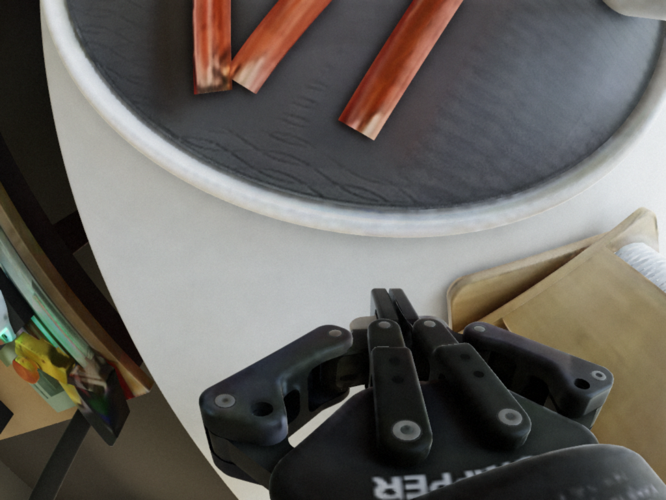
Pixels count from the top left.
[INFO] distance from the reddish-brown stick seen at [402, 64] to the surface at [645, 227]: 22 cm.
[INFO] depth reading for the surface at [66, 129]: 18 cm.
[INFO] depth order the surface at [191, 234] vs the reddish-brown stick seen at [402, 64] - farther: The surface at [191, 234].
